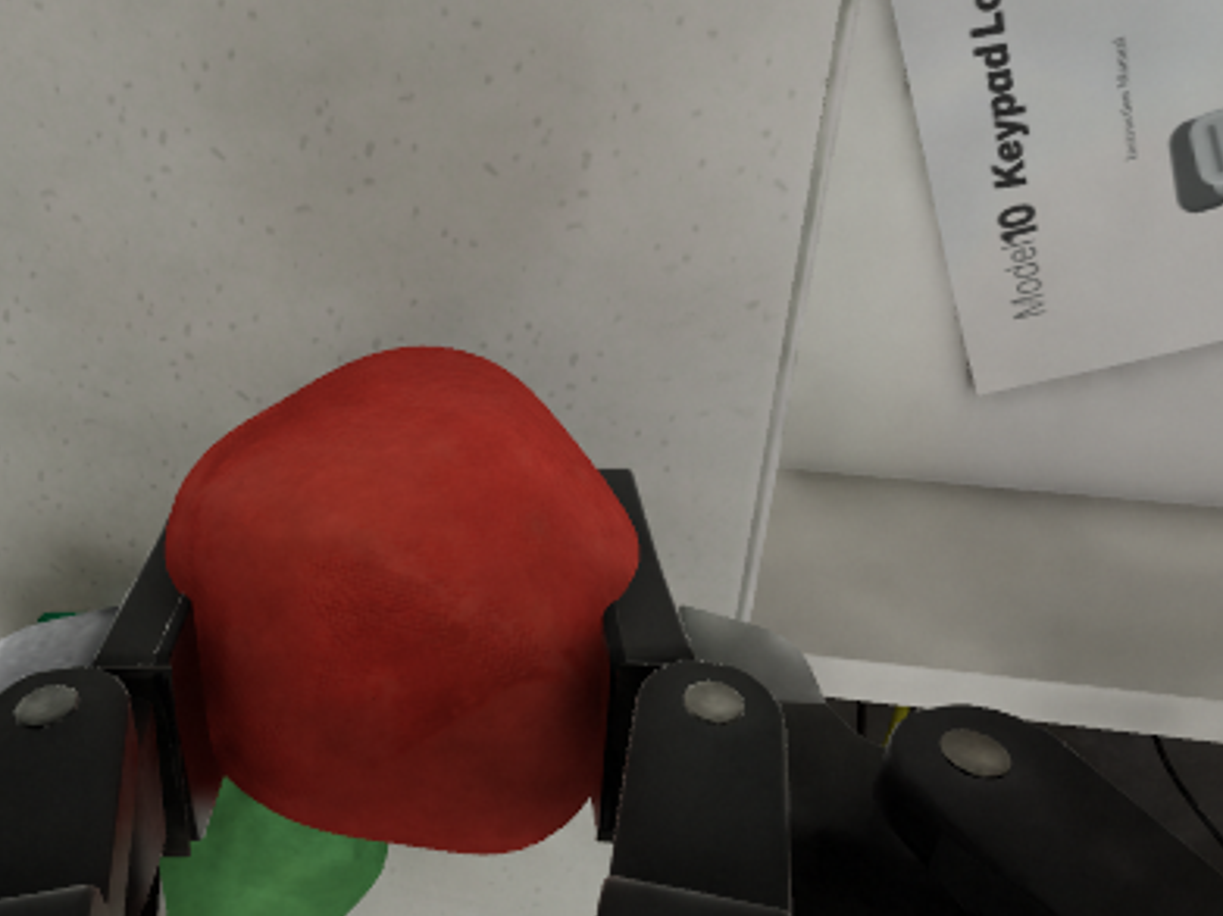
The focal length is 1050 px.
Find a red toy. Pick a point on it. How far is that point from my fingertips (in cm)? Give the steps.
Where the fingertips would meet: at (417, 532), depth: about 12.9 cm
Red toy: at (323, 583), depth: about 9.0 cm
Forward = object depth - fingertip depth = 9.0 - 12.9 = -3.9 cm
Right of the fingertips: about -0.6 cm
Down from the fingertips: about -0.1 cm
Distance = sqrt(forward^2 + right^2 + down^2) = sqrt((-3.9)^2 + (-0.6)^2 + (-0.1)^2) = 3.9 cm
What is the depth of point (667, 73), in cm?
14.3
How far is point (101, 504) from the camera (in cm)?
19.3
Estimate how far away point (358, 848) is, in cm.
18.0
